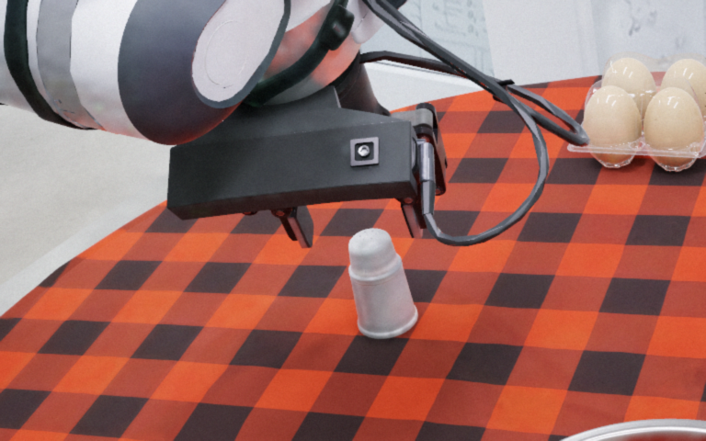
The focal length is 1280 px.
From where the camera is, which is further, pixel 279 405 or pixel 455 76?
pixel 455 76

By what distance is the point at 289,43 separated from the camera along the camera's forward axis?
2.122 feet

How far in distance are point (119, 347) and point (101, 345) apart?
1.6 cm

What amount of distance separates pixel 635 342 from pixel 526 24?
119.7 cm

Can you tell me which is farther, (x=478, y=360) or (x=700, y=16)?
(x=700, y=16)

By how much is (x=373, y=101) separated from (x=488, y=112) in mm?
412

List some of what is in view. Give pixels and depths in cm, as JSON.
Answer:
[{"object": "egg", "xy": [609, 126], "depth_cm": 97.8}, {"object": "light grey shaker", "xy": [379, 266], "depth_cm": 85.9}]

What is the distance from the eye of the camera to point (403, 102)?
2.239 m

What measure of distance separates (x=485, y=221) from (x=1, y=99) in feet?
1.522

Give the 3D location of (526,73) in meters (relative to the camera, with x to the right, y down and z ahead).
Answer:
(0.272, -0.230, 2.012)

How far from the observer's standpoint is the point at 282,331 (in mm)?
916

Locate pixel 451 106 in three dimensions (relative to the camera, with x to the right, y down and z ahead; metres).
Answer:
(0.089, -0.103, 1.158)

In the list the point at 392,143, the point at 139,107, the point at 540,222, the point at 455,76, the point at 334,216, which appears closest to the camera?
the point at 139,107

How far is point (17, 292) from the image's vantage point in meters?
2.489

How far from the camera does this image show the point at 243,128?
0.674 metres

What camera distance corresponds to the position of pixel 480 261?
0.939 meters

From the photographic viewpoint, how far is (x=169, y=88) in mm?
550

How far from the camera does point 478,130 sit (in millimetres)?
1109
